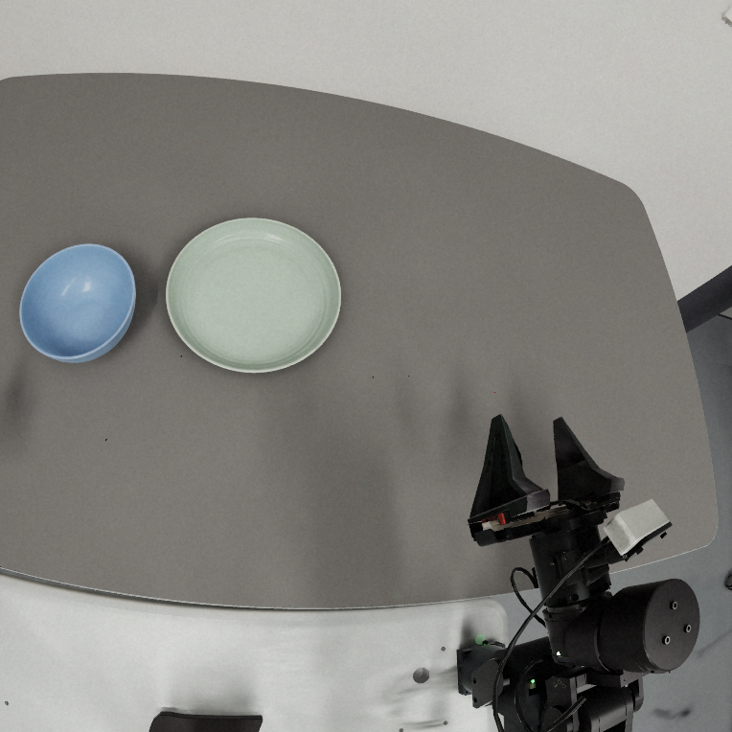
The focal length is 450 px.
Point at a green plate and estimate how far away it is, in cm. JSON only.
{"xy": [259, 270], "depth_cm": 51.6}
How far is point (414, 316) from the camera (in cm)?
56.1
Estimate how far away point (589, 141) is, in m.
0.77
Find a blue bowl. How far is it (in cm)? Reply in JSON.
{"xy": [67, 314], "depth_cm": 42.3}
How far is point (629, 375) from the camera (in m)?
0.64
